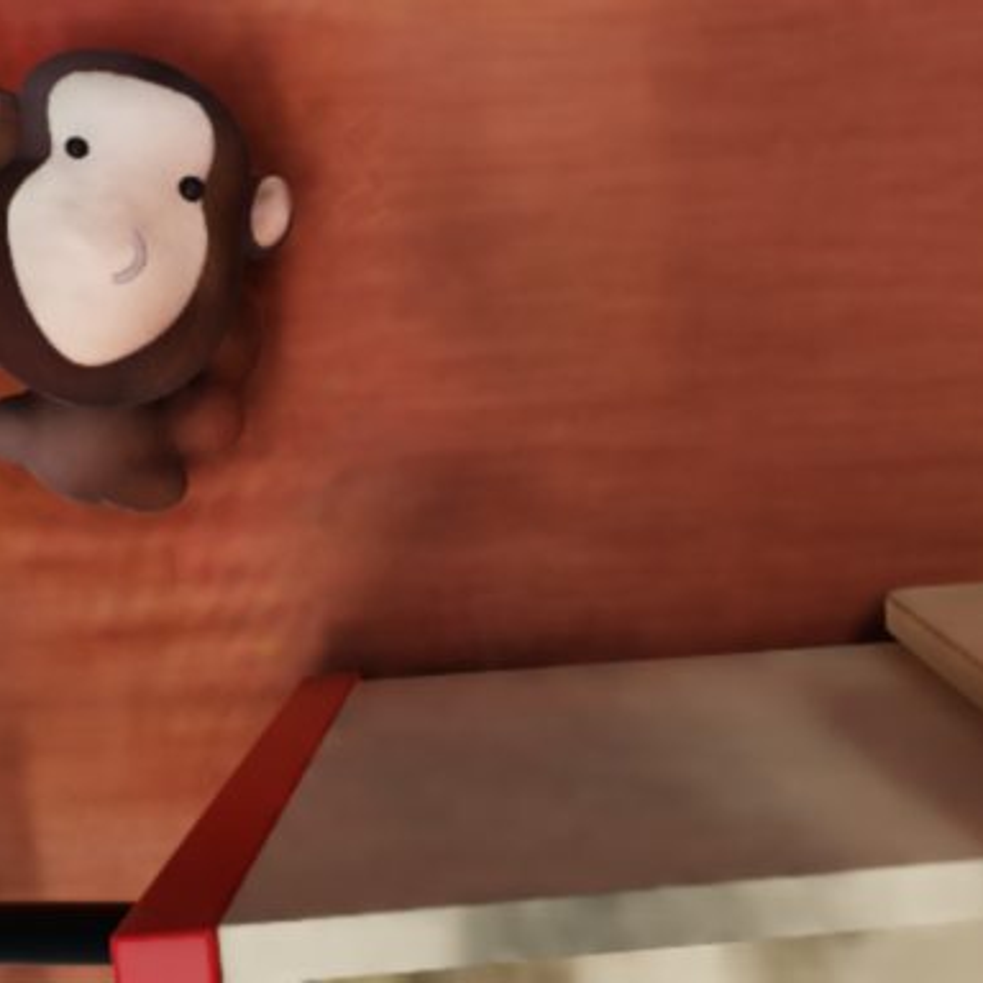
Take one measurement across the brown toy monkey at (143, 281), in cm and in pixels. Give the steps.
Actual size ≈ 6.1 cm
Edges: (143, 56), (143, 511)
Size in pixels = 511 − 56 = 455 px
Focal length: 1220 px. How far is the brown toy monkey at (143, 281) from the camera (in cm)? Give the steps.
Distance = focal length × actual size / size in pixels = 1220 × 6.1 / 455 = 16.4 cm
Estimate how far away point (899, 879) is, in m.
0.11
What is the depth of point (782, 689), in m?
0.17
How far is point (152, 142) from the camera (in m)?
0.16
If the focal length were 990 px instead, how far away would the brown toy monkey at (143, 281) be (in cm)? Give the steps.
Distance = focal length × actual size / size in pixels = 990 × 6.1 / 455 = 13.3 cm
